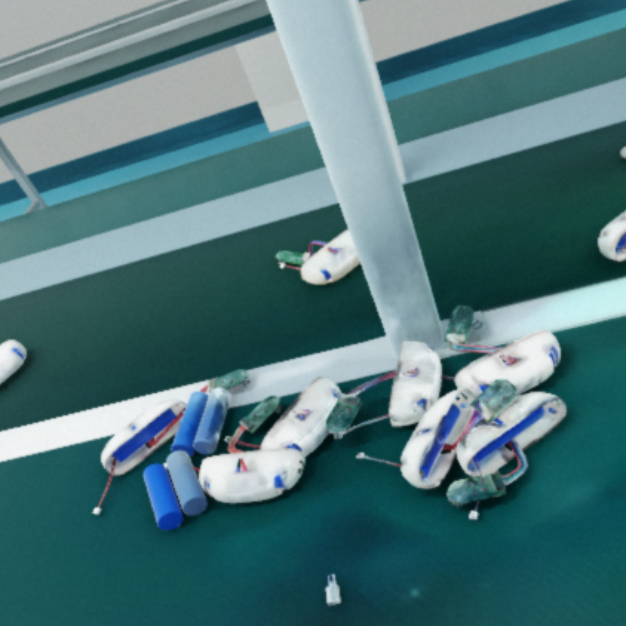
depth at the grey strut located at 352,146 (centimeters)	50.2
shallower of pixel 337,353 and pixel 414,208	pixel 337,353
Euclidean distance pixel 432,91 to the grey strut located at 352,146 (centimeters)	73.4
range to pixel 570,267 (centimeters)	64.0
pixel 414,457 camera range (centimeters)	47.9
direct distance pixel 223,155–pixel 570,267 (centimeters)	79.3
